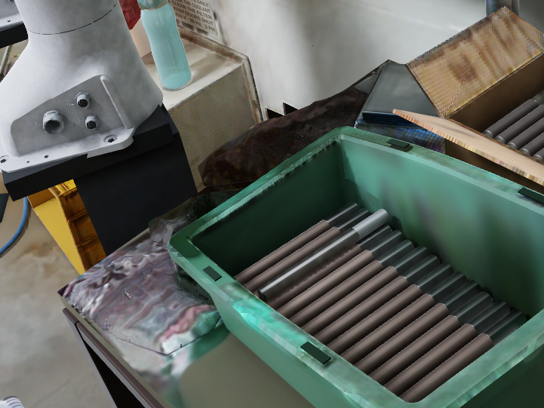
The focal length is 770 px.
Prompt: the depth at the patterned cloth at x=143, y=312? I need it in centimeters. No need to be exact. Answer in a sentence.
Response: Seen from the camera, the patterned cloth at x=143, y=312 lies at a depth of 71 cm.

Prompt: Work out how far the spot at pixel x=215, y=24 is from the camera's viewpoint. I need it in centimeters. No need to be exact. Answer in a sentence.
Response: Along the camera's viewing axis, the spot at pixel x=215, y=24 is 177 cm out.

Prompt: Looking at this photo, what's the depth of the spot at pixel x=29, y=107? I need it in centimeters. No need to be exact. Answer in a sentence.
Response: The picture puts the spot at pixel x=29, y=107 at a depth of 87 cm.

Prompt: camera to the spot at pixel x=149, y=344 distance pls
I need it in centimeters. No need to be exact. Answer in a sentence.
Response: The spot at pixel x=149, y=344 has a depth from the camera of 68 cm.

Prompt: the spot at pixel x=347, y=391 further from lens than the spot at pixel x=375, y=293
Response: no

